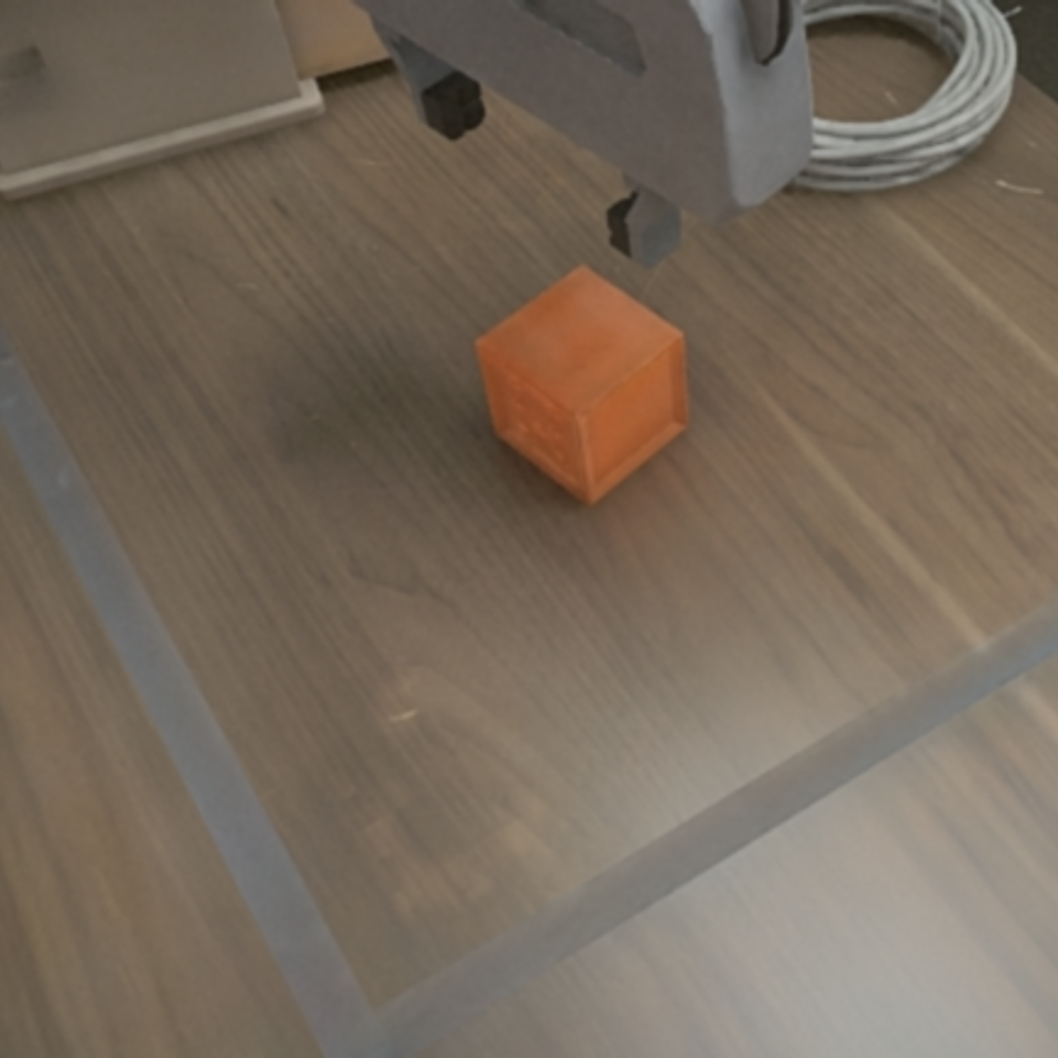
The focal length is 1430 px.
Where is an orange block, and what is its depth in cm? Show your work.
Location: (586, 368)
Edge pixels: (525, 306), (650, 457)
Apparent size = √((650 - 525)² + (457 - 306)²) = 196 px
Actual size ≈ 7.4 cm
Distance from the camera = focal length × actual size / apparent size = 1430 × 7.4 / 196 = 54.0 cm
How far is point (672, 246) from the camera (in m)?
0.45
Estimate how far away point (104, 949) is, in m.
0.44
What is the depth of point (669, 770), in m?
0.47
